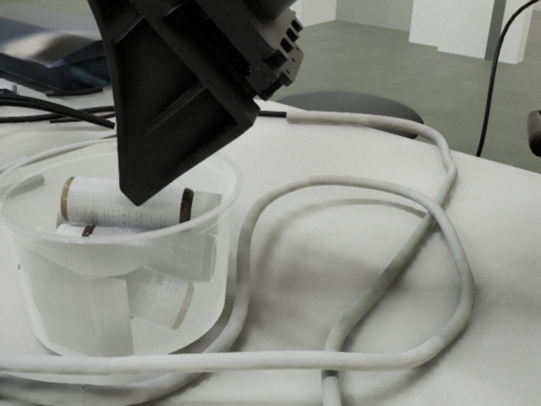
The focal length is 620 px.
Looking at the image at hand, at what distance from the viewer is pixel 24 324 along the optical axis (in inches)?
12.37

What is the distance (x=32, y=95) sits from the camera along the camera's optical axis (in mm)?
665

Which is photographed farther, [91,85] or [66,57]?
[91,85]

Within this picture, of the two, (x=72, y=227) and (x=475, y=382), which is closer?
(x=475, y=382)

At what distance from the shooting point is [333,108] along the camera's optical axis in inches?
53.60

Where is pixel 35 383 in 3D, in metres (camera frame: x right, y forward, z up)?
(-0.100, 0.264, -0.077)

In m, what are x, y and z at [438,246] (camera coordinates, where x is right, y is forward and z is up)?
(0.106, 0.392, -0.028)

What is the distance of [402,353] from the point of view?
272 mm

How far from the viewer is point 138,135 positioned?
0.267 m

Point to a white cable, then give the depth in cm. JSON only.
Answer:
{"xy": [424, 130], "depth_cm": 56.3}

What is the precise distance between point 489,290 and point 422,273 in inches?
1.49

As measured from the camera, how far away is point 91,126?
1.904 ft

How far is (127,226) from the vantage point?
1.003 ft

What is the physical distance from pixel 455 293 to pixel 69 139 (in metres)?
0.362

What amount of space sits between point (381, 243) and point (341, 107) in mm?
1004

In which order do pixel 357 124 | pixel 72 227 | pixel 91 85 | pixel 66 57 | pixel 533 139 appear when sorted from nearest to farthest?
pixel 72 227, pixel 533 139, pixel 357 124, pixel 66 57, pixel 91 85

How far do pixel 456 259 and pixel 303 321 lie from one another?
0.339 feet

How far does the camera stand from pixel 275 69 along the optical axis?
0.773 ft
